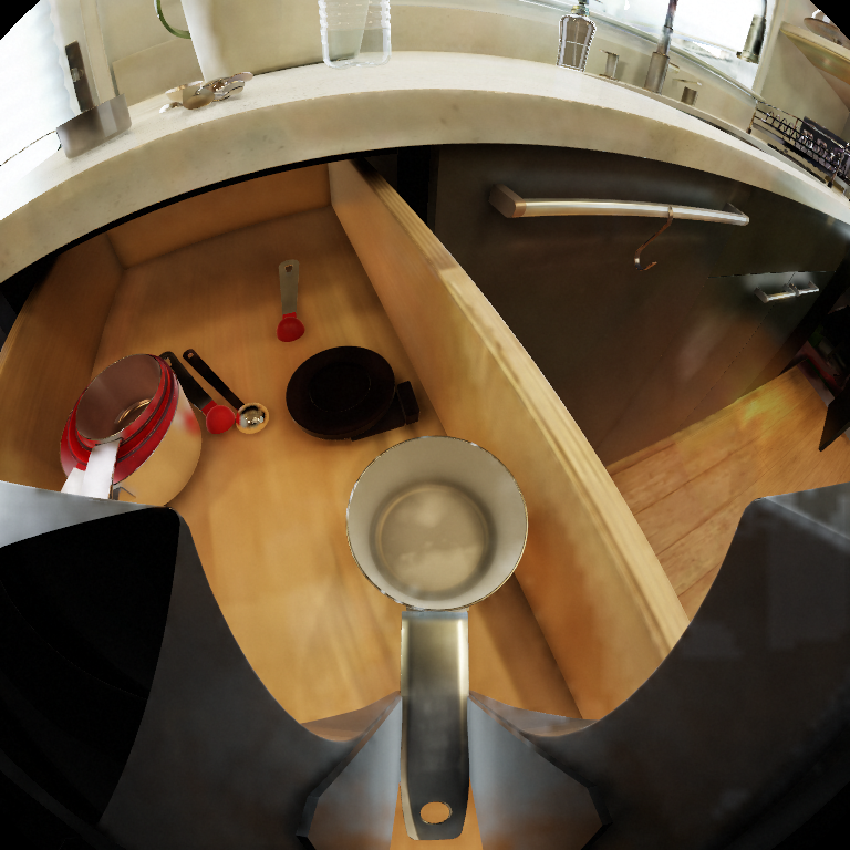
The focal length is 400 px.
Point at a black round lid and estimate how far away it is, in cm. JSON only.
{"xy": [321, 391], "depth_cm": 21.7}
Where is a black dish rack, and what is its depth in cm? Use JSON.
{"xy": [763, 131], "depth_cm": 63.0}
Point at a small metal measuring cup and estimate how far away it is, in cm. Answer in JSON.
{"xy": [445, 558], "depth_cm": 13.7}
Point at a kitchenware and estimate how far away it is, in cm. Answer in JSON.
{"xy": [180, 445], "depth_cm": 17.3}
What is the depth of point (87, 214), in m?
0.134
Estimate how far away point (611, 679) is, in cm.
10.7
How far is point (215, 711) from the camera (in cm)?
1.4
